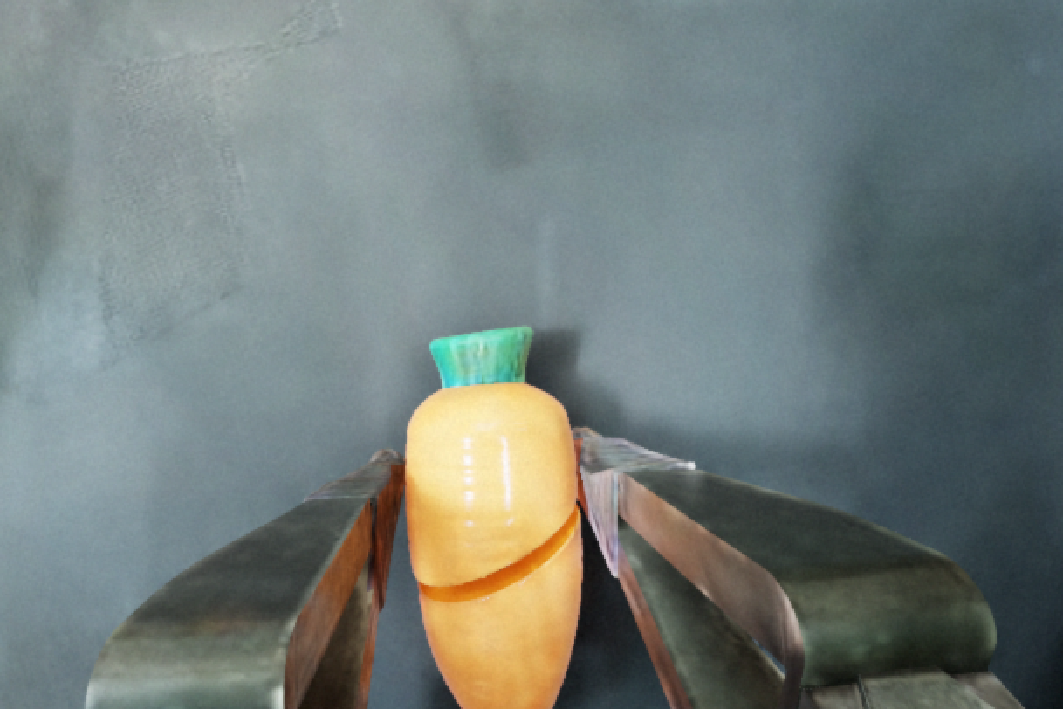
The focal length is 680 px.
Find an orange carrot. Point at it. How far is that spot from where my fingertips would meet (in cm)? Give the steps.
Where the fingertips would meet: pixel (485, 456), depth ~ 14.9 cm
Orange carrot: pixel (498, 482), depth ~ 12.0 cm
Ahead = object depth - fingertip depth = 12.0 - 14.9 = -2.9 cm
Right of the fingertips ~ 0.1 cm
Down from the fingertips ~ 0.1 cm
Distance = sqrt(ahead**2 + right**2 + down**2) = sqrt((-2.9)**2 + 0.1**2 + 0.1**2) = 2.9 cm
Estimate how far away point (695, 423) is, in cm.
16.0
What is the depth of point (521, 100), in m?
0.157
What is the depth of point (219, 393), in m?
0.158
